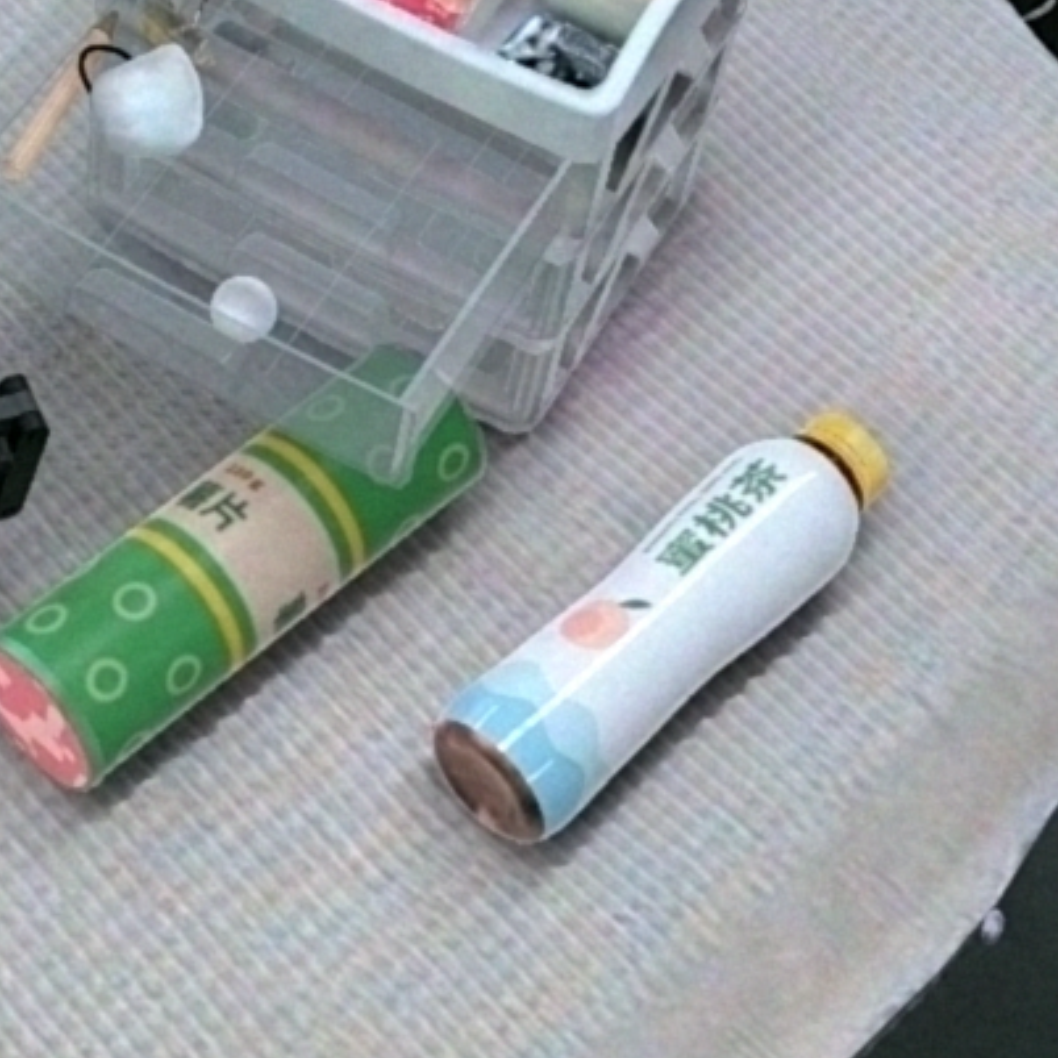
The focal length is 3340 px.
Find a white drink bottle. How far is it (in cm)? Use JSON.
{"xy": [661, 609], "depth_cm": 125.6}
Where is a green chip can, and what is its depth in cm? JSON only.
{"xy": [201, 585], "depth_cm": 122.7}
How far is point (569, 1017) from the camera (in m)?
1.218
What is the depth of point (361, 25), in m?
1.210
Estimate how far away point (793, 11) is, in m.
1.514
